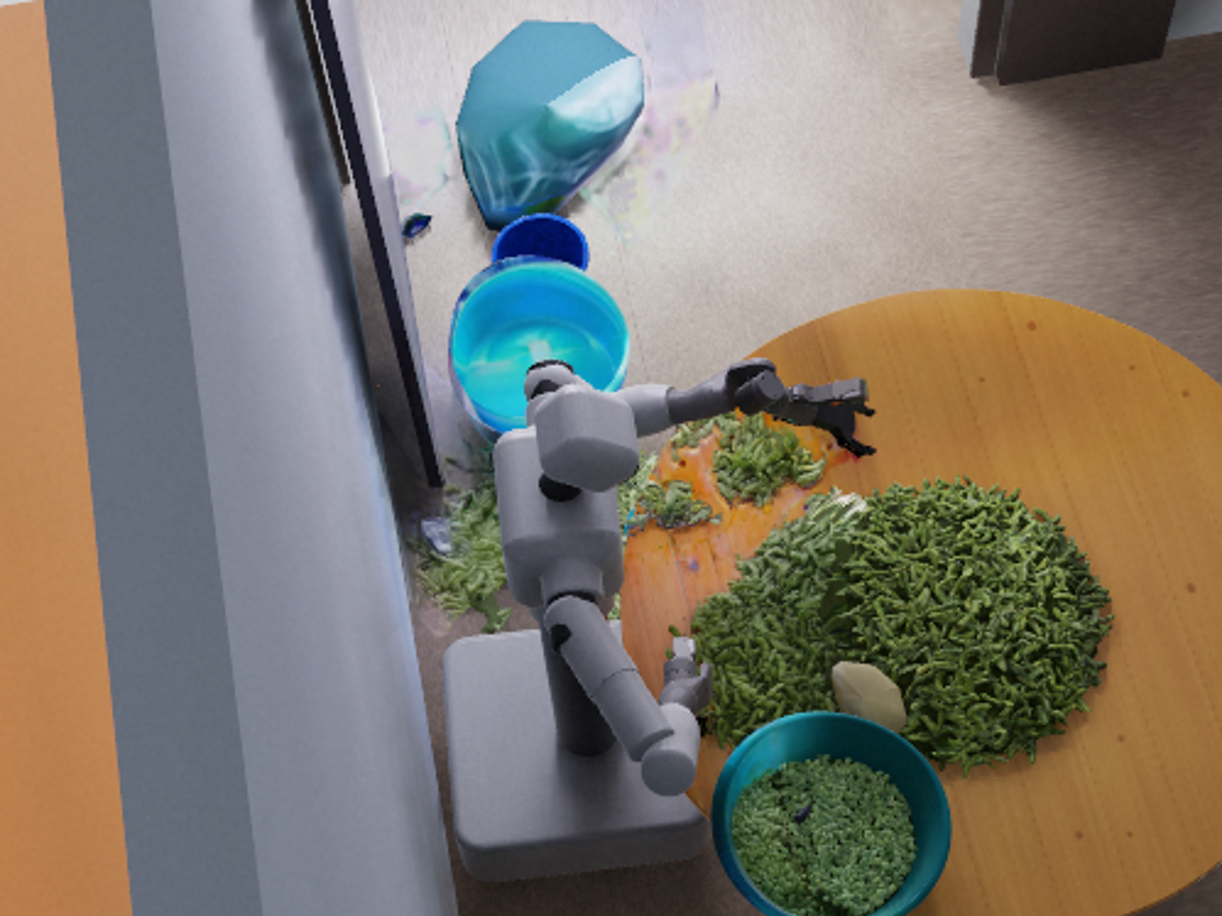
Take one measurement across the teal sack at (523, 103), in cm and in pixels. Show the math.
Real size ~ 41.0 cm
Edges: (480, 60), (594, 174)
Size in pixels = sqrt((594 - 480)**2 + (174 - 60)**2) = 161 px
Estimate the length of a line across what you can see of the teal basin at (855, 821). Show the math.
Real size ~ 41.8 cm
Edges: (715, 785), (944, 861)
Size in pixels = sqrt((944 - 715)**2 + (861 - 785)**2) = 241 px
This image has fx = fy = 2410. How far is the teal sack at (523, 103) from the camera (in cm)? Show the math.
Distance = focal length * real size / size in pixels = 2410 * 41.0 / 161 = 613.7 cm
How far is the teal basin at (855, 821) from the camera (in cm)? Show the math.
Distance = focal length * real size / size in pixels = 2410 * 41.8 / 241 = 418.0 cm
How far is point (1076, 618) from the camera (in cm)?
445.9
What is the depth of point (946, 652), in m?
4.383
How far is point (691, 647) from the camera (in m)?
4.288
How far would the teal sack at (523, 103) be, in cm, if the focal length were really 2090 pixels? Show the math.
Distance = focal length * real size / size in pixels = 2090 * 41.0 / 161 = 532.2 cm
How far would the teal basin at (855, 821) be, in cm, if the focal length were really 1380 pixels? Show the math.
Distance = focal length * real size / size in pixels = 1380 * 41.8 / 241 = 239.4 cm
